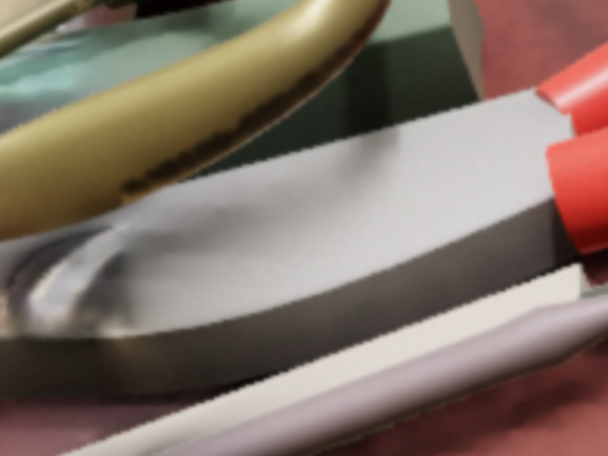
depth reading for the red handled pliers at <482, 200> (meters):
0.506
point <153, 144> z distance from camera (meters):
0.506
measured depth of point <330, 321> (meters):
0.508
direct distance the red handled pliers at <482, 200>–point <17, 221> (meters):
0.049
